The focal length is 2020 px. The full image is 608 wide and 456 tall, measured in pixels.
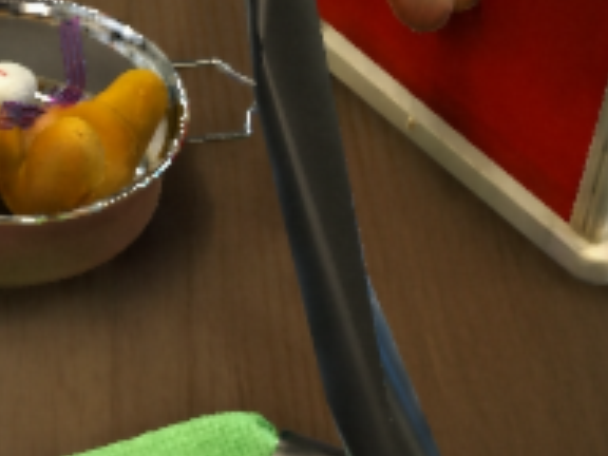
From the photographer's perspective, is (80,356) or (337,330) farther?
(80,356)

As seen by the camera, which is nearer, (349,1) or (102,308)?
(102,308)

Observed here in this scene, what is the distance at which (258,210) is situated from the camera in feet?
1.81

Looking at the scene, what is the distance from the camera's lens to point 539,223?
55.0 centimetres

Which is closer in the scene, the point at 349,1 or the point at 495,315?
the point at 495,315

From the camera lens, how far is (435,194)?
1.861 ft

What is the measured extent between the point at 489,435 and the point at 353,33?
0.15 meters

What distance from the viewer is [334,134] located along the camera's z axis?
149mm

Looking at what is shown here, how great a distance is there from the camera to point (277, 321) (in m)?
0.52

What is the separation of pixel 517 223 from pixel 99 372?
13.0cm

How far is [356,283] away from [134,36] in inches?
16.41

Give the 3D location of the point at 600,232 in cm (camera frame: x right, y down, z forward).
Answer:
(7.8, 0.1, 54.1)

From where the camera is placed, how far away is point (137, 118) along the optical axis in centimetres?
53.0

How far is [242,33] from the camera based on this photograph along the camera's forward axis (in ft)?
2.02

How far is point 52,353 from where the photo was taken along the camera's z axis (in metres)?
0.50

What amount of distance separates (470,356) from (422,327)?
0.01 metres

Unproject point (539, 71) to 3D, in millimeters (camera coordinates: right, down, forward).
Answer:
(62, -41, 538)
